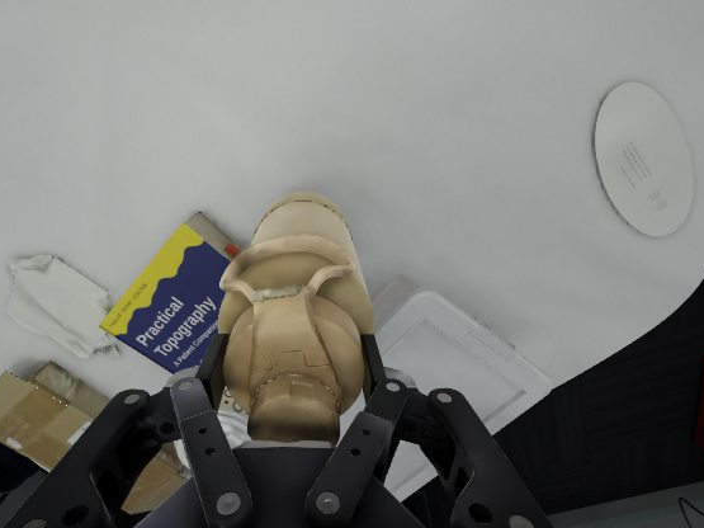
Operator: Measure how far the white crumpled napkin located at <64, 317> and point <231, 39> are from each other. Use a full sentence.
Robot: The segment joining the white crumpled napkin located at <64, 317> and point <231, 39> has a length of 15.4 in.
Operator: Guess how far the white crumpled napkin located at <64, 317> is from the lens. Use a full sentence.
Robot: Looking through the camera, the white crumpled napkin located at <64, 317> is about 16.5 in away.
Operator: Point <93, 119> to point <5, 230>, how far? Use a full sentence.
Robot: Taking depth into account, point <93, 119> and point <5, 230> are 7.3 in apart.
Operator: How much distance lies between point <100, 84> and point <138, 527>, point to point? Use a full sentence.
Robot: The vector from point <100, 84> to point <138, 527> has a length of 16.5 in.
